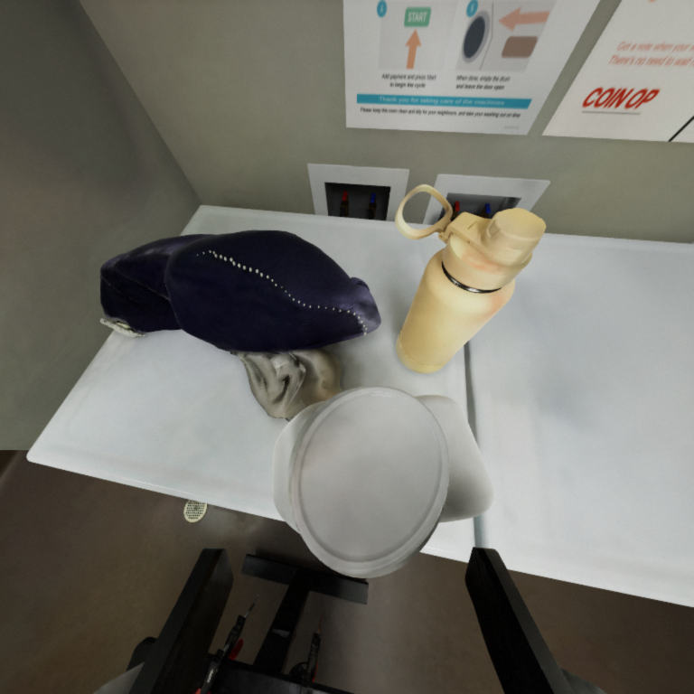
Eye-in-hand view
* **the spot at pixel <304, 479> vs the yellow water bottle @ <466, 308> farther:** The yellow water bottle @ <466, 308>.
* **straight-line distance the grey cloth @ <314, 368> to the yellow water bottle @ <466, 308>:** 22.4 centimetres.
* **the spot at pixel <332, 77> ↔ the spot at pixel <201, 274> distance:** 50.4 centimetres.
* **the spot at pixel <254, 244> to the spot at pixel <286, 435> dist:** 28.2 centimetres.
